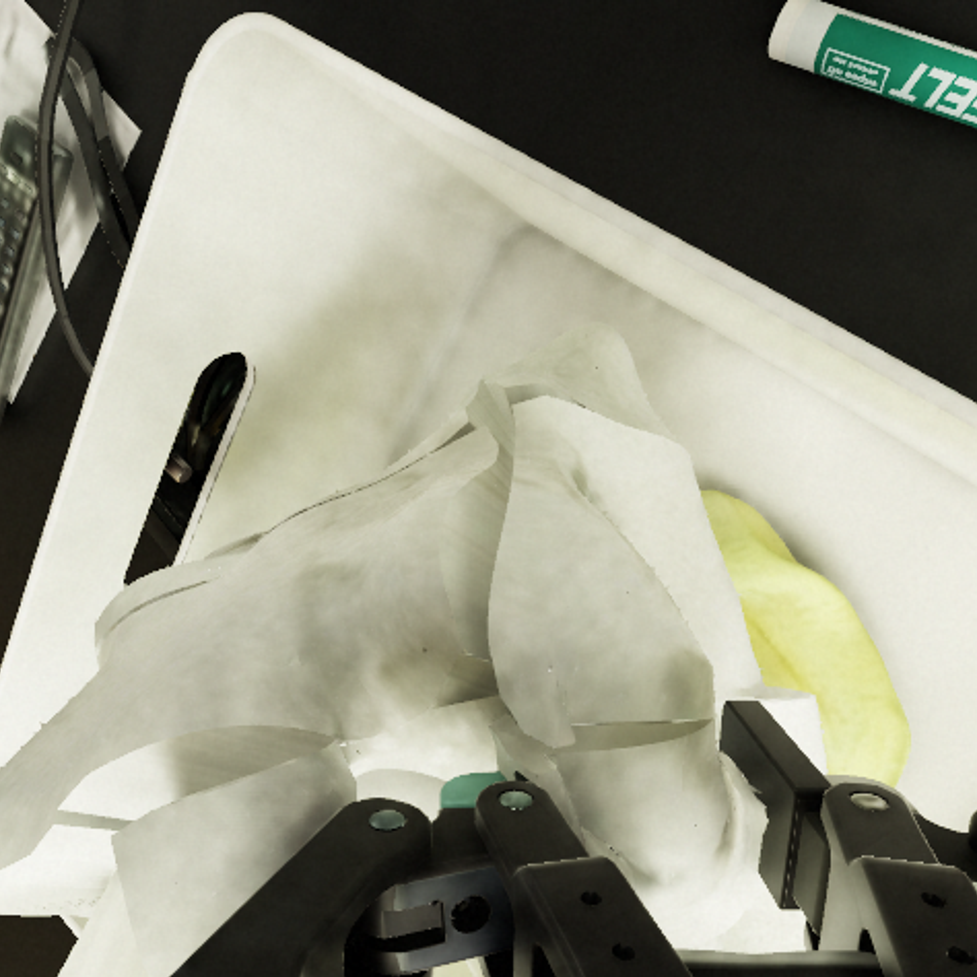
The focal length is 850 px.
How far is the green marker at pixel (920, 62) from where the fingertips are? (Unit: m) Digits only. 0.240
